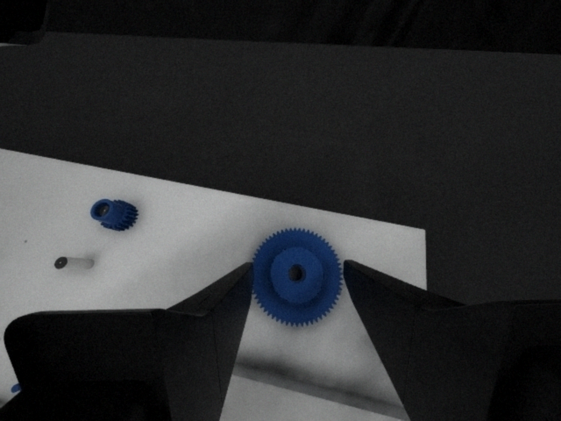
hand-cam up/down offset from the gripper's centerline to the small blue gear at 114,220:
0.02 m up
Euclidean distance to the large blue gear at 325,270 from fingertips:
0.03 m
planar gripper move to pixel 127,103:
0.17 m left, 0.12 m up
